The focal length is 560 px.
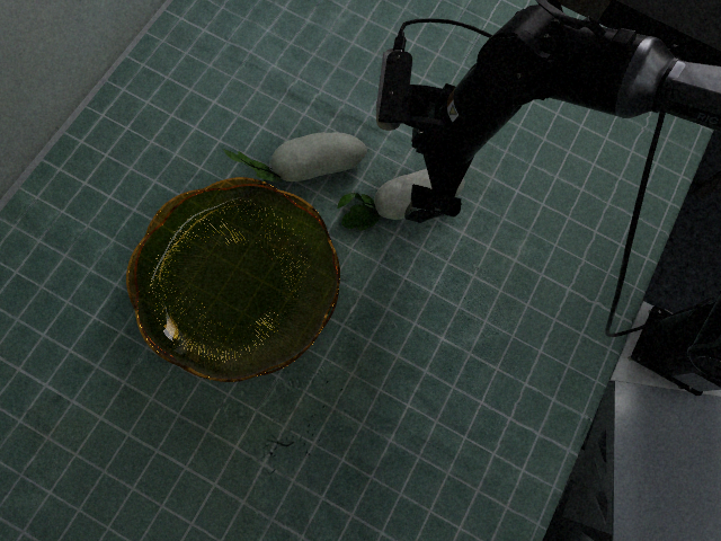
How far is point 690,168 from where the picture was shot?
80.3cm

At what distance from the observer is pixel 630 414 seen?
0.712 meters

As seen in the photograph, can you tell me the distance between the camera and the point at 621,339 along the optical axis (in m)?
0.727

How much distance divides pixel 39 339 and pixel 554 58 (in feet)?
2.124

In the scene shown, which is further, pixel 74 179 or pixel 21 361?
pixel 74 179

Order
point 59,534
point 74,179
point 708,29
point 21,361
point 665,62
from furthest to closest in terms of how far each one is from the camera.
point 708,29, point 74,179, point 21,361, point 59,534, point 665,62

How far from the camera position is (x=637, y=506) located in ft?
2.294

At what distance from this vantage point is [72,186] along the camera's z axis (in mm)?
746

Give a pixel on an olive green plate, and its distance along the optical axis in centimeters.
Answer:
(211, 312), 69.0 centimeters

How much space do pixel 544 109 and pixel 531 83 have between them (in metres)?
0.415

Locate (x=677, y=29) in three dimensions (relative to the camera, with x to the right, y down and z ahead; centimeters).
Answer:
(96.1, -72.9, 169.5)

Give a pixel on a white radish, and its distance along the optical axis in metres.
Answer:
[391,207], 0.719 metres

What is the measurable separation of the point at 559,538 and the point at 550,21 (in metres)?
0.844

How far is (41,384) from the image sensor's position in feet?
2.208

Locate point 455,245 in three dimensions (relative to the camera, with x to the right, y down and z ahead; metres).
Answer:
(0.127, -0.034, 0.750)

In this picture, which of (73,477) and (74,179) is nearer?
(73,477)

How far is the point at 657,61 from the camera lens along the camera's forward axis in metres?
0.385

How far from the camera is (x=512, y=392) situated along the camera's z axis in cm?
70.0

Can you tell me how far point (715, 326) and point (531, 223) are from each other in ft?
0.853
